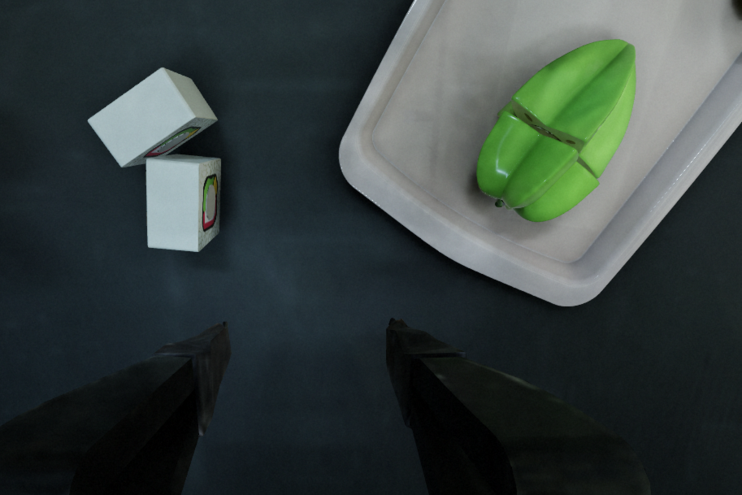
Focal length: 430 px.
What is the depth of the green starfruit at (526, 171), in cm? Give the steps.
True span ≈ 4.7 cm
Opposite edges: (481, 147), (580, 201)
Apparent span = √((580 - 481)² + (201 - 147)²) = 113 px
Distance from the camera = focal length × true span / apparent span = 430 × 4.7 / 113 = 17.9 cm
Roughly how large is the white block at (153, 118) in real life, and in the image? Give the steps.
True span ≈ 4.8 cm
Opposite edges: (108, 150), (197, 88)
Apparent span = √((197 - 108)² + (150 - 88)²) = 108 px
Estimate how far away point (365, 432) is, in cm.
24.9
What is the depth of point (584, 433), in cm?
6.9
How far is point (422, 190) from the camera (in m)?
0.207
